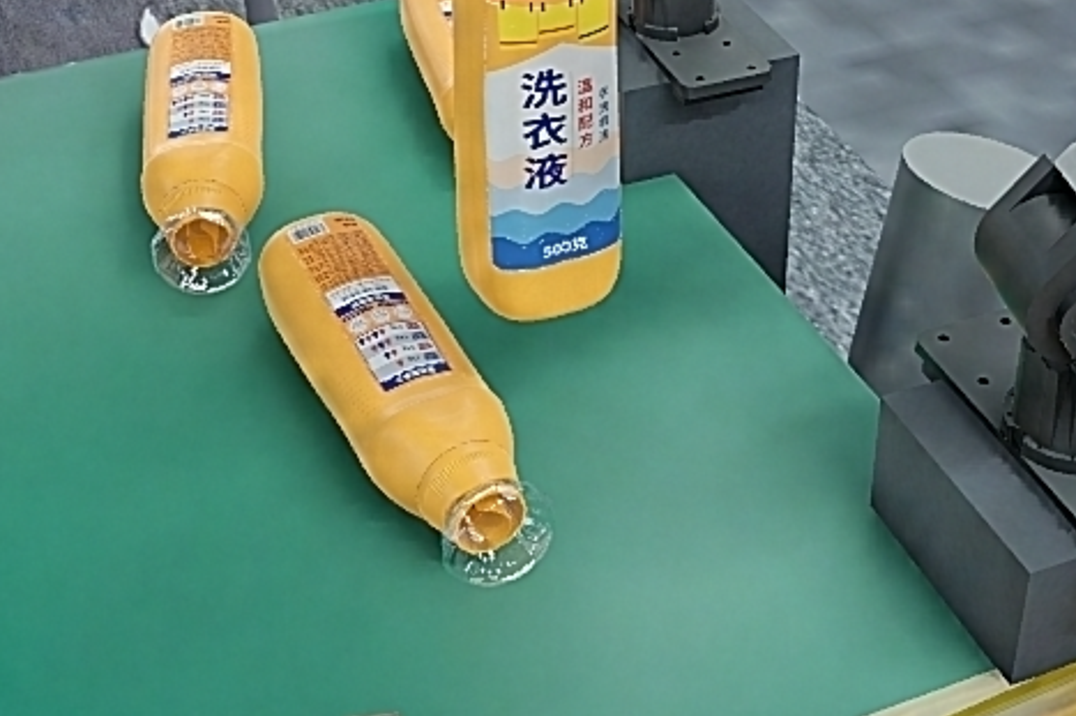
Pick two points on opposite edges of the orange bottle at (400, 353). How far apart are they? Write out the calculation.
Actual size ≈ 8.5 cm
Edges: (326, 405), (444, 323)
Apparent size = √((444 - 326)² + (405 - 323)²) = 144 px
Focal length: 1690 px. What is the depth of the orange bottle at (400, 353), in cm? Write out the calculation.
Distance from the camera = focal length · actual size / apparent size = 1690 · 8.5 / 144 = 99.8 cm
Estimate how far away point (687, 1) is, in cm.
123.1
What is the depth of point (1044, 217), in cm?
80.4
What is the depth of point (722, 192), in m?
1.28
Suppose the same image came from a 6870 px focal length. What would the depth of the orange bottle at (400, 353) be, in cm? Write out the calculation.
Distance from the camera = focal length · actual size / apparent size = 6870 · 8.5 / 144 = 405.5 cm
